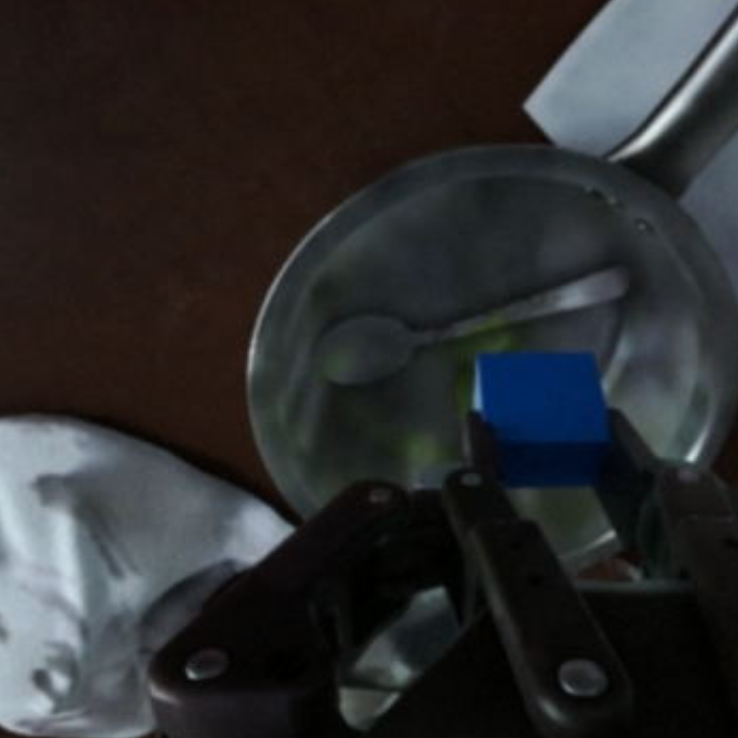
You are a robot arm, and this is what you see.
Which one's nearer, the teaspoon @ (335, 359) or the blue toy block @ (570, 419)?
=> Looking at the teaspoon @ (335, 359) and the blue toy block @ (570, 419), the camera sits closer to the blue toy block.
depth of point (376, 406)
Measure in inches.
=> The image puts point (376, 406) at a depth of 11.2 inches.
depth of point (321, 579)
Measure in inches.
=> The camera sees point (321, 579) at a depth of 3.7 inches.
